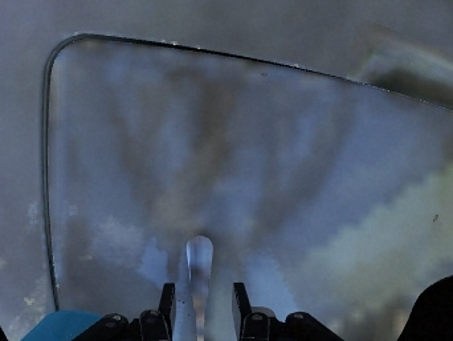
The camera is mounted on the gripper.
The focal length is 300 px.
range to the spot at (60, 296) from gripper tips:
11 cm
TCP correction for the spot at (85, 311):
left 9 cm, down 3 cm
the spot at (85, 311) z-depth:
19 cm
